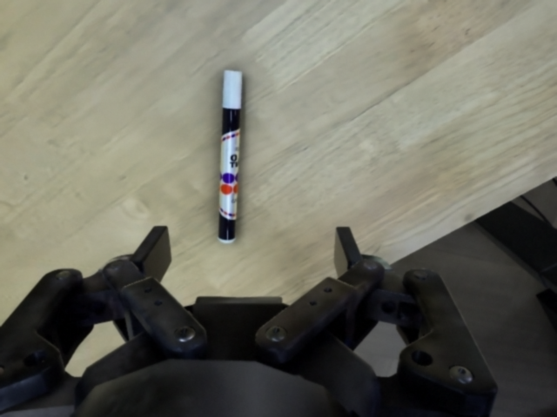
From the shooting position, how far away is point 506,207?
790 mm

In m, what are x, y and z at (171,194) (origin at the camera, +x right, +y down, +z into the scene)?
(-0.096, -0.013, 0.333)

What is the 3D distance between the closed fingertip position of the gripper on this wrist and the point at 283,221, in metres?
0.136

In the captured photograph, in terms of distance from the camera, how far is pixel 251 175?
32.5 cm

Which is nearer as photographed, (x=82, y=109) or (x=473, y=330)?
(x=82, y=109)

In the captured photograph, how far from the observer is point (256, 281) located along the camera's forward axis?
14.34 inches

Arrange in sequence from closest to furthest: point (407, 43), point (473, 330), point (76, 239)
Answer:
point (407, 43) < point (76, 239) < point (473, 330)

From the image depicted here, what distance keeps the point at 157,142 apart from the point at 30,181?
0.404 feet

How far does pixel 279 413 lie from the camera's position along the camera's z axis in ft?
0.212

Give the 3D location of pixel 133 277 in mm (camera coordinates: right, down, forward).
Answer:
(-54, 26, 139)

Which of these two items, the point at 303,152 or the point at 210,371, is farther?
the point at 303,152

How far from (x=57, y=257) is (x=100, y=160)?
11.3 cm

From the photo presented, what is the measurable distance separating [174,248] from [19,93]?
180mm

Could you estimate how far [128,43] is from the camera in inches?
11.35

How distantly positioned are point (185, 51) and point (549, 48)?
0.913 feet

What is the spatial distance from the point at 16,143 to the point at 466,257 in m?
1.150

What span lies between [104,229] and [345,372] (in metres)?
0.305

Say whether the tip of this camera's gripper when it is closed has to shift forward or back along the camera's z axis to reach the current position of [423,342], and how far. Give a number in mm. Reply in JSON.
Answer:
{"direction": "back", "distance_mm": 97}

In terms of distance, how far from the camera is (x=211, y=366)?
0.232 feet

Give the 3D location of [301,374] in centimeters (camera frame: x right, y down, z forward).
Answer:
(0.6, 4.5, 10.1)

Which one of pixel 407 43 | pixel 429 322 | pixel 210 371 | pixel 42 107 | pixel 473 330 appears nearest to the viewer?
pixel 210 371

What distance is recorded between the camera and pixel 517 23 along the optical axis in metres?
0.278

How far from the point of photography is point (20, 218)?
0.345m

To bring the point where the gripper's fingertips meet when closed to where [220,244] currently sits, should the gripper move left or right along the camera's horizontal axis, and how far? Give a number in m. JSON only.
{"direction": "left", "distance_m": 0.041}

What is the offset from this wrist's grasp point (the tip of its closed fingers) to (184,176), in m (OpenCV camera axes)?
(-0.068, -0.041, 0.121)

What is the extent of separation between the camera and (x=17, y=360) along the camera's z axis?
102mm

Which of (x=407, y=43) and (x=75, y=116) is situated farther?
(x=75, y=116)
